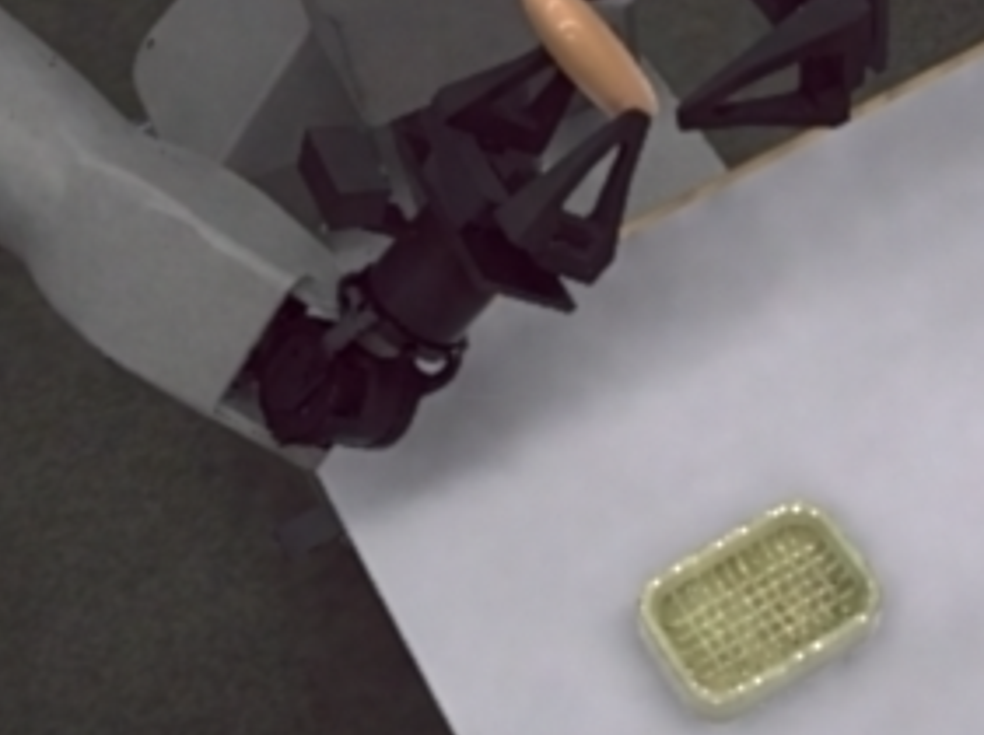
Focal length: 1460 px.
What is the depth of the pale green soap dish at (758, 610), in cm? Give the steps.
Real size ~ 12.7 cm
Edge pixels: (661, 668), (857, 551)
Size in the image = sqrt((857 - 661)**2 + (668 - 551)**2) = 228 px
Distance from the camera = focal length * real size / size in the image = 1460 * 12.7 / 228 = 81.3 cm
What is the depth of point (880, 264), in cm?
94.5
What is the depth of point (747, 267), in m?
0.955
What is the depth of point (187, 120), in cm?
138.6
